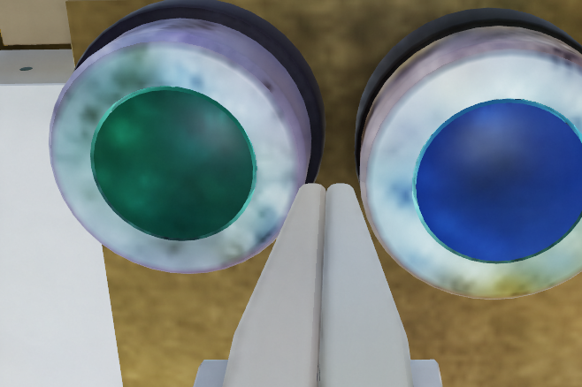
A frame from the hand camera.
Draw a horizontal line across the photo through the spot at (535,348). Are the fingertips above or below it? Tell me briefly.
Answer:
In the photo, the fingertips are above the spot at (535,348).
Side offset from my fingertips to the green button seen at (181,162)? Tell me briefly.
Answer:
About 0.036 m to the left, I think.
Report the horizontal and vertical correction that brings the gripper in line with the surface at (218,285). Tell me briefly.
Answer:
About 0.037 m to the left and 0.061 m down.
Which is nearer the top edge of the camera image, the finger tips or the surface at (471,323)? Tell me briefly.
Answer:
The finger tips are nearer the top of the camera image than the surface at (471,323).
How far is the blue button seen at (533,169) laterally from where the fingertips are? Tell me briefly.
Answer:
Around 0.049 m to the right.
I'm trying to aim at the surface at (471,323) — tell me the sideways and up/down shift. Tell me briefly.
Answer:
Roughly 0.046 m to the right and 0.074 m down.
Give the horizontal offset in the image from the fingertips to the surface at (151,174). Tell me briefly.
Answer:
Roughly 0.044 m to the left for the surface at (151,174).
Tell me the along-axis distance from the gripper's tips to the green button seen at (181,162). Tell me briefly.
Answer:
0.039 m ahead.
